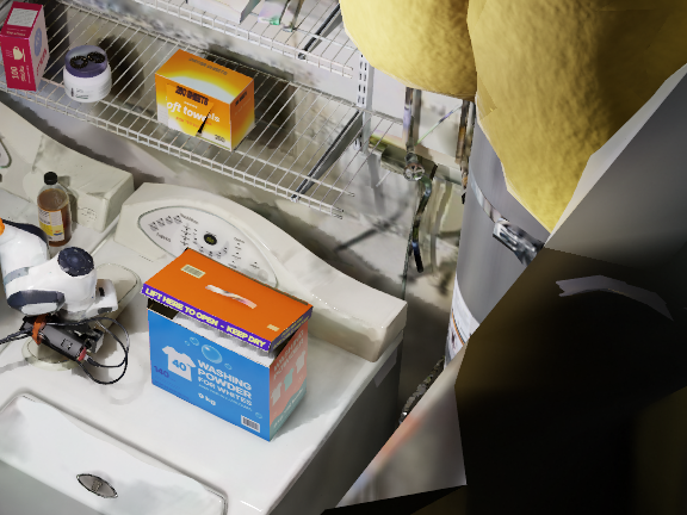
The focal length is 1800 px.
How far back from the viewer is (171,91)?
12.162 feet

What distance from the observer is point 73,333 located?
366.1 cm

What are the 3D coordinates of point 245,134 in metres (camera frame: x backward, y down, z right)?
(-3.771, -0.258, -0.205)

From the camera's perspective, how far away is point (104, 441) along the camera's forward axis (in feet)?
11.869

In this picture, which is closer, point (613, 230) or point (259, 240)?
point (613, 230)

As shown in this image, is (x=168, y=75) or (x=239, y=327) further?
(x=168, y=75)

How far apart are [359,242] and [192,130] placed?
25.14 inches

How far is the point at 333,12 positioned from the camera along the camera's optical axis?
137.86 inches

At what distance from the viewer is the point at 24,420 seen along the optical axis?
3.678 m

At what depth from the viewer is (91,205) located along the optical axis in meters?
3.992

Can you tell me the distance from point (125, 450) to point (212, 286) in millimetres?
400

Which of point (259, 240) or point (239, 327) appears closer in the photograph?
point (239, 327)

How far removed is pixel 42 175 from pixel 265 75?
553mm

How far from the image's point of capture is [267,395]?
11.534 feet

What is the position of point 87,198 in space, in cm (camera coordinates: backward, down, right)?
(-399.0, -13.0, -56.5)

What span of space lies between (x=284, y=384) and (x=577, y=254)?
4.954ft

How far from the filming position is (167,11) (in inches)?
137.51
